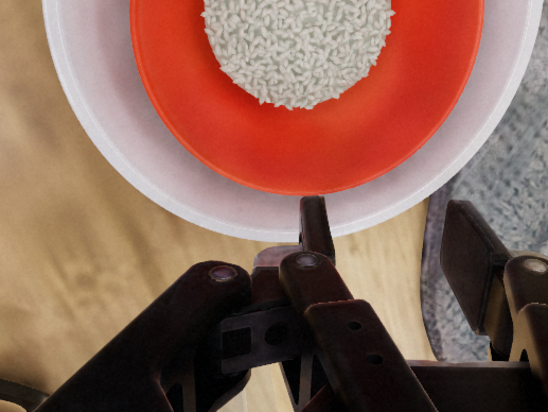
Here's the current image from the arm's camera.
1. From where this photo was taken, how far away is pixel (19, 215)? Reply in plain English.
Pixel (19, 215) lies at roughly 24.8 cm from the camera.
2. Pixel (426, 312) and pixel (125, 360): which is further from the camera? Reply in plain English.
As for pixel (426, 312) and pixel (125, 360), the farther away is pixel (426, 312).
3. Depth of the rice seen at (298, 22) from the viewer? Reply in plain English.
Seen from the camera, the rice seen at (298, 22) lies at a depth of 20.2 cm.
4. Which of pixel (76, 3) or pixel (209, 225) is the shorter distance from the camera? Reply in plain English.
Of pixel (76, 3) and pixel (209, 225), the shallower in depth is pixel (76, 3).
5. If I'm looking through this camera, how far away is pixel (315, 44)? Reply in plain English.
The estimated depth of pixel (315, 44) from the camera is 20.8 cm.
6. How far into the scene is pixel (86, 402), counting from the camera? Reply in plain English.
In camera coordinates, pixel (86, 402) has a depth of 8.6 cm.
